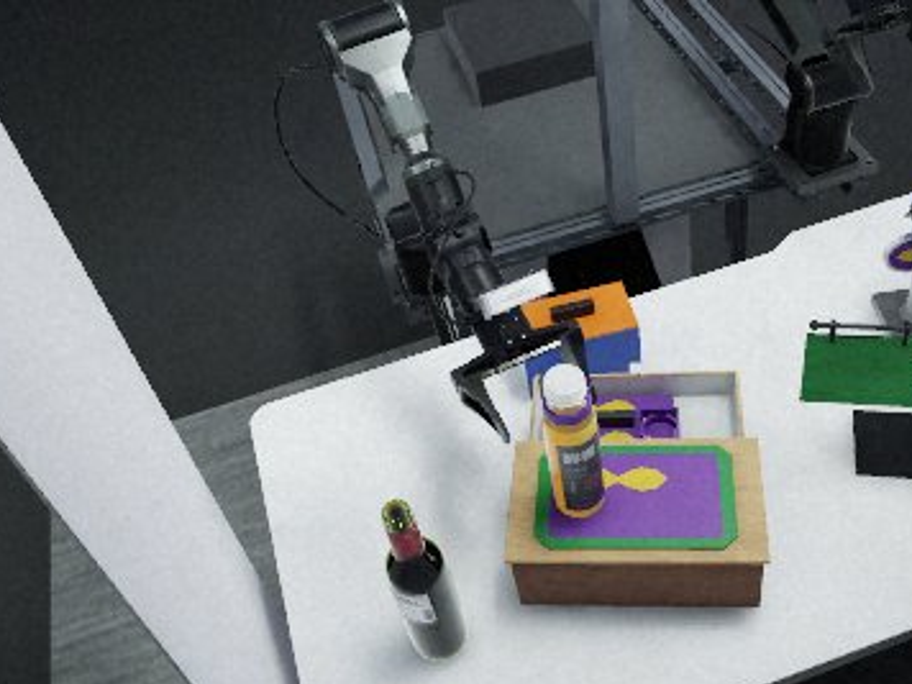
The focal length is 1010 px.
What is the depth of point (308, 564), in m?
1.182
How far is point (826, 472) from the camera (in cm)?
117.0
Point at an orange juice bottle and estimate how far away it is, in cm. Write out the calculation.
Pixel: (582, 454)
Endpoints: (548, 468), (601, 462)
Size in the image = √((601 - 548)² + (468 - 462)²) = 53 px
Physical size ≈ 5.3 cm
Distance = focal length × physical size / size in the image = 1010 × 5.3 / 53 = 101.0 cm
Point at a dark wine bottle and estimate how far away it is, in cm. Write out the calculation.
Pixel: (431, 585)
Endpoints: (390, 589), (450, 569)
Size in the image = √((450 - 390)² + (589 - 569)²) = 63 px
Physical size ≈ 6.0 cm
Distance = focal length × physical size / size in the image = 1010 × 6.0 / 63 = 96.2 cm
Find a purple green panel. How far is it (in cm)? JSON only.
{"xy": [687, 488], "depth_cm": 105.6}
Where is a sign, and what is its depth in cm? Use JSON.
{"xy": [869, 365], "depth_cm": 108.0}
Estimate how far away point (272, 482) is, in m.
1.274
